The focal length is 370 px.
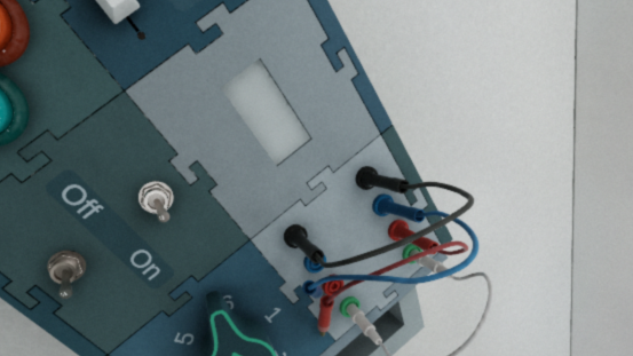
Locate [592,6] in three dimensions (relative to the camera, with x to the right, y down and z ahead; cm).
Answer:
(24.3, -15.1, 36.5)

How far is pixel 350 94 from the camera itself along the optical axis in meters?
0.217

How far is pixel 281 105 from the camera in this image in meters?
0.204

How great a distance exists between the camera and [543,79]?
382mm

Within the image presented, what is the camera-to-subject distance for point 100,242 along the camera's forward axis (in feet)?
0.585

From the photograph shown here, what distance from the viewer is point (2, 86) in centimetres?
14.8

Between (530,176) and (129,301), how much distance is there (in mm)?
390

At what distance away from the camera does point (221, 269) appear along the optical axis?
0.207m

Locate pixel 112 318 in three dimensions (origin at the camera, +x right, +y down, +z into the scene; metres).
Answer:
(-0.110, 0.076, 0.188)

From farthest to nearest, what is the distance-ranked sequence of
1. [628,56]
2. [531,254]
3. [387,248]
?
[531,254] > [628,56] > [387,248]

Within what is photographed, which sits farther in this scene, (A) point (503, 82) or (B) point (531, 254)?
(B) point (531, 254)

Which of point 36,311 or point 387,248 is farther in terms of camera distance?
point 36,311

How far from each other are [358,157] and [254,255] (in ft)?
0.279

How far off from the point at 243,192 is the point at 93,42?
9.8cm

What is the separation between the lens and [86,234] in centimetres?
17.5

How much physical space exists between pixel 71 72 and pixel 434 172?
293 mm

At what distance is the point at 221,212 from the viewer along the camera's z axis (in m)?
0.200
